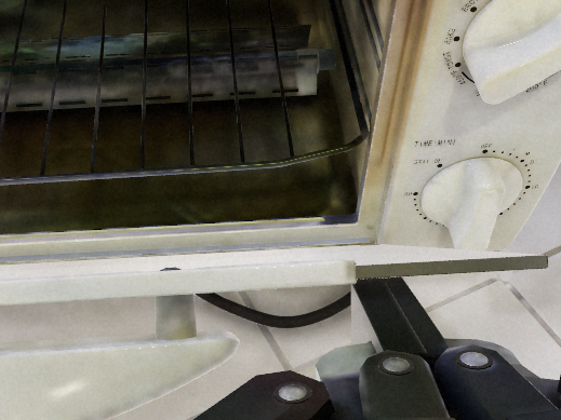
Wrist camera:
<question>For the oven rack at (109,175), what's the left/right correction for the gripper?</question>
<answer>3 inches left</answer>
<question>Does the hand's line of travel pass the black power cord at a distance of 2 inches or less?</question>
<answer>no</answer>
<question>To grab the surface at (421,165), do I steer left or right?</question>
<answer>right</answer>
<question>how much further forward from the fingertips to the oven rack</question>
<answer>5 inches</answer>
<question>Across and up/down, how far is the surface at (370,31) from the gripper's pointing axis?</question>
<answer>1 inch right, 2 inches up</answer>
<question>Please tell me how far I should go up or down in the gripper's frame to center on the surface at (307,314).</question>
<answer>3 inches down</answer>
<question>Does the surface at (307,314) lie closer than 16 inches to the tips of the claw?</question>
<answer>yes</answer>
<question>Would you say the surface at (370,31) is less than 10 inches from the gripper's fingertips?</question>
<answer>yes</answer>
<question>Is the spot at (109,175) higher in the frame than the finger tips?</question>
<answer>yes</answer>
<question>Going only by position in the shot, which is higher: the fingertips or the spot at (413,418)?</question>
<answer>the fingertips</answer>
